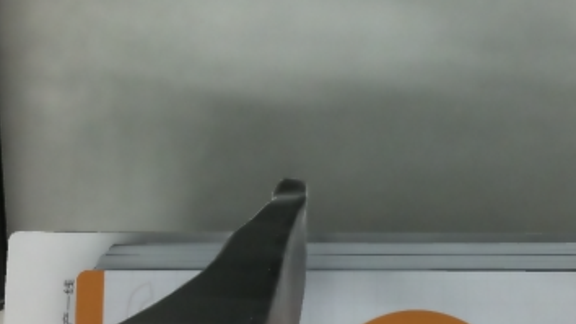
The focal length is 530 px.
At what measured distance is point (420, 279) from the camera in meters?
0.125

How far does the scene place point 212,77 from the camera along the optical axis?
0.209 m

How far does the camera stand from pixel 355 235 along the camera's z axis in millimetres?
143

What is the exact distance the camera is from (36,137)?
213 mm

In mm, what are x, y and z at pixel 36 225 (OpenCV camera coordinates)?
(-97, 24, 212)

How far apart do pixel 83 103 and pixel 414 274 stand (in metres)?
0.149

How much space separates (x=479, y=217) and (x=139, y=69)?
145mm

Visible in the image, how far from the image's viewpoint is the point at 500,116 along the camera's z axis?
20.1 centimetres

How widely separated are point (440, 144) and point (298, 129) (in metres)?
0.055

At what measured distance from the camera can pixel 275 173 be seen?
206 millimetres

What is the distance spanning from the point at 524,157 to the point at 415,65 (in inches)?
2.17

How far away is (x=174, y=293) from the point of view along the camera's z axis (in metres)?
0.072

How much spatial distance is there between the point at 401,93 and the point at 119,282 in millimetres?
125

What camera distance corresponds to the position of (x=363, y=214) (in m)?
0.203

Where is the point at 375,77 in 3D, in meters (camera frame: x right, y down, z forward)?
(0.035, -0.033, 0.205)

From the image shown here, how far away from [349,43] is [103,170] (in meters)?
0.108

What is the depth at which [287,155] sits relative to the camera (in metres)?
0.206

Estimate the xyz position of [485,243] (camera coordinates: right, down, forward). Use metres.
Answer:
(0.054, 0.022, 0.140)
